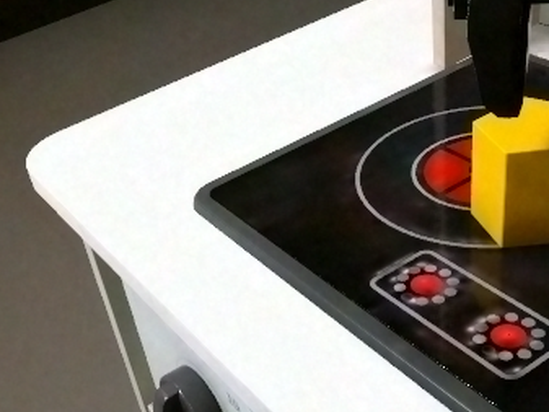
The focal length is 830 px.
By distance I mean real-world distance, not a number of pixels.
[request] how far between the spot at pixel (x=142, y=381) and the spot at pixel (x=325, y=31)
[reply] 9 inches.
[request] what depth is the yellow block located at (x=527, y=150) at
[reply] 11 inches.
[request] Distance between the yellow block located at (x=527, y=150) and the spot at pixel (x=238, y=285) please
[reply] 4 inches.
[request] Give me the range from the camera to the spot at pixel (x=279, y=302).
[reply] 12 inches.
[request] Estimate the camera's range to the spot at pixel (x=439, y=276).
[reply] 12 inches.
